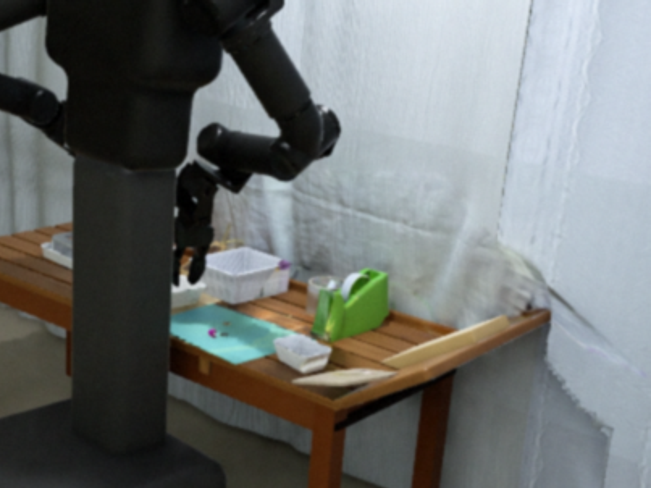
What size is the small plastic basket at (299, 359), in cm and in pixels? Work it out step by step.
Actual size ~ 11.4 cm
Edge pixels: (274, 339), (325, 365)
Size in the image = sqrt((325 - 274)**2 + (365 - 339)**2) = 57 px
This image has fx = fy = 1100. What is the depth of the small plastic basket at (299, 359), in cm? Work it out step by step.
Depth = focal length * actual size / size in the image = 1100 * 11.4 / 57 = 220.0 cm
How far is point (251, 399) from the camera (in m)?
2.164
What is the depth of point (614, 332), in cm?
206.6
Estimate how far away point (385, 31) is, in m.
2.283
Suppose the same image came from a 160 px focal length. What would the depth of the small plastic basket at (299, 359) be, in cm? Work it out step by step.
Depth = focal length * actual size / size in the image = 160 * 11.4 / 57 = 32.0 cm
